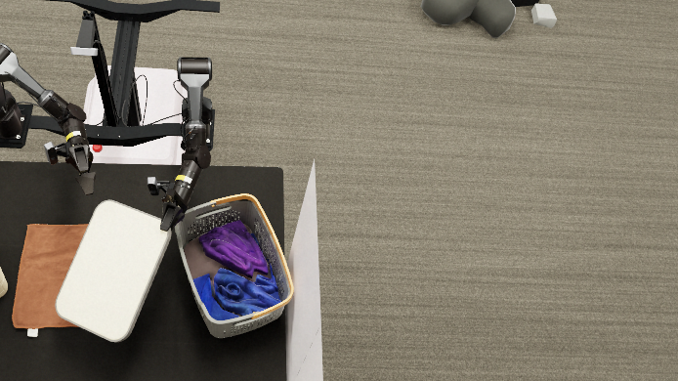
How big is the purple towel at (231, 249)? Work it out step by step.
Actual size ≈ 19.6 cm
Edges: (216, 226), (250, 278)
Size in pixels = √((250 - 216)² + (278 - 226)²) = 62 px
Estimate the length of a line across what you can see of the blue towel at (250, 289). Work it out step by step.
Actual size ≈ 18.9 cm
Edges: (215, 293), (278, 287)
Size in pixels = √((278 - 215)² + (293 - 287)²) = 63 px
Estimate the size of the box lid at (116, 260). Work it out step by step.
Actual size ≈ 34.5 cm
Edges: (87, 330), (138, 210)
Size in pixels = √((138 - 87)² + (330 - 210)²) = 130 px
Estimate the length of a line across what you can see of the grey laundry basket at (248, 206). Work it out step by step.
Actual size ≈ 39.5 cm
Edges: (213, 200), (256, 328)
Size in pixels = √((256 - 213)² + (328 - 200)²) = 135 px
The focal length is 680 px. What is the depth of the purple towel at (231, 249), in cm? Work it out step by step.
Distance = focal length · actual size / size in pixels = 680 · 19.6 / 62 = 215.0 cm
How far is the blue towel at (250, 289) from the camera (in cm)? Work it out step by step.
Distance = focal length · actual size / size in pixels = 680 · 18.9 / 63 = 204.0 cm
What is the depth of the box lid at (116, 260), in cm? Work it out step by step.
Distance = focal length · actual size / size in pixels = 680 · 34.5 / 130 = 180.5 cm
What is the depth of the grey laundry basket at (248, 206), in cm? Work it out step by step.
Distance = focal length · actual size / size in pixels = 680 · 39.5 / 135 = 199.0 cm
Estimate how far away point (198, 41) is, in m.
3.503
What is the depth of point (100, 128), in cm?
235.0
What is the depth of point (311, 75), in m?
3.482
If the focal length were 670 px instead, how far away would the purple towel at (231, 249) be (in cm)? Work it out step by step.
Distance = focal length · actual size / size in pixels = 670 · 19.6 / 62 = 211.8 cm
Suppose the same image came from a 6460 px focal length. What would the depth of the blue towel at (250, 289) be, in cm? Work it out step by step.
Distance = focal length · actual size / size in pixels = 6460 · 18.9 / 63 = 1938.0 cm
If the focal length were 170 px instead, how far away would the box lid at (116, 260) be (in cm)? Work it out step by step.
Distance = focal length · actual size / size in pixels = 170 · 34.5 / 130 = 45.1 cm
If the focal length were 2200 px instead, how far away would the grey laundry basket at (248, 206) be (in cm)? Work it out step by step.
Distance = focal length · actual size / size in pixels = 2200 · 39.5 / 135 = 643.7 cm
